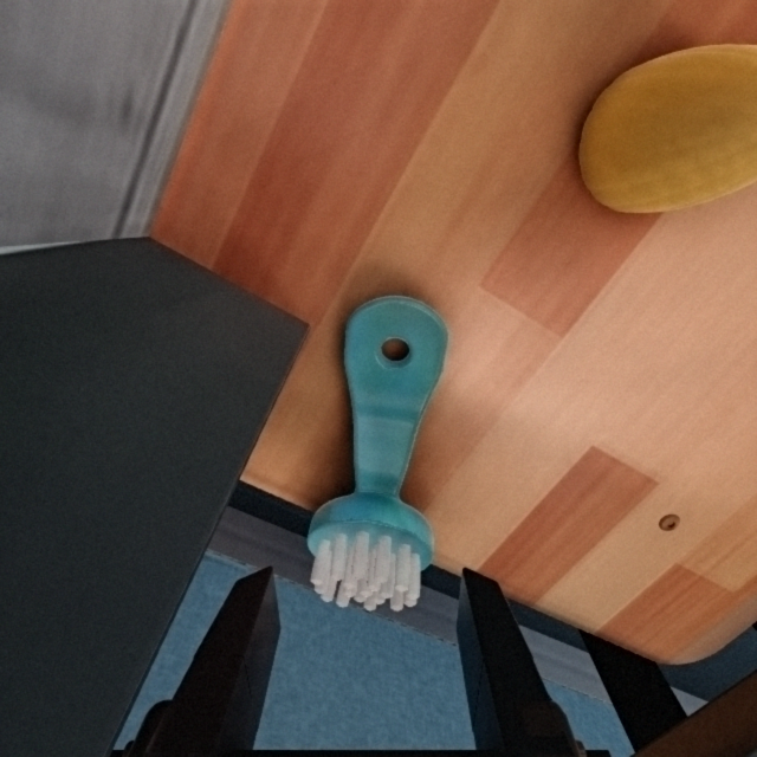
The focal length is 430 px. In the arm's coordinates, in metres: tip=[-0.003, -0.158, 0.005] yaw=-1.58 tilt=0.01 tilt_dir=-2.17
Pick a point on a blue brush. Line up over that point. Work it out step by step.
Blue brush: at (376, 532)
Going straight down, the gripper lands at: (363, 574)
Gap right in the picture ~ 0.004 m
Gap up in the picture ~ 0.016 m
Picture right, in the arm's axes = (cos(yaw), sin(yaw)) = (cos(-1.58), sin(-1.58)) = (-0.009, -1.000)
Picture up, in the arm's axes = (-sin(yaw), cos(yaw)) = (1.000, -0.009)
Move = gap right * picture right + gap up * picture up = 0.004 * (-0.009, -1.000) + 0.016 * (1.000, -0.009) = (0.016, -0.004) m
New position = tip + move = (-0.003, -0.158) + (0.016, -0.004) = (0.013, -0.162) m
Distance to move = sqrt(0.016**2 + (-0.004)**2) = 0.016 m
Lined up before moving (within 0.02 m)? 0.016 < 0.02, so yes
